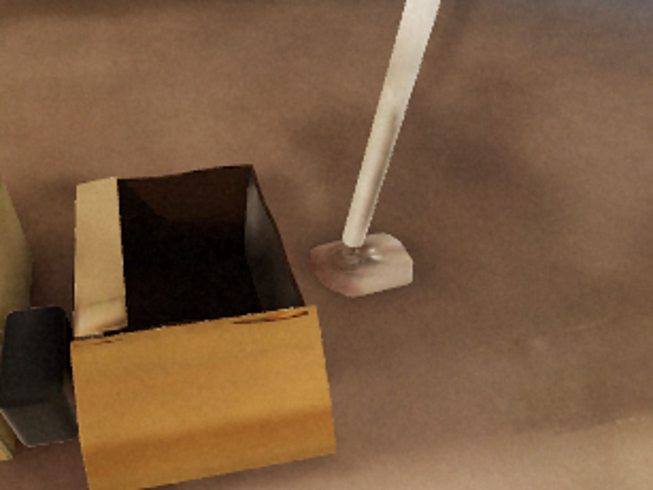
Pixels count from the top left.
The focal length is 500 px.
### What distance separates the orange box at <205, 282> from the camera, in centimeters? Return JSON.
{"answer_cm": 75.6}

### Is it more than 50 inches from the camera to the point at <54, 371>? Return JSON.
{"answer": false}

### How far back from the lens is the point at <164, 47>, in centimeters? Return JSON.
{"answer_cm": 130.4}

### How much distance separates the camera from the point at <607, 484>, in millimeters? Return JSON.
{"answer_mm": 666}

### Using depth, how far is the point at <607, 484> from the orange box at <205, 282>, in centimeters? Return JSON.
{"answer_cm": 56.2}

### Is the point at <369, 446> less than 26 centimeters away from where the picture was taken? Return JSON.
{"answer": false}

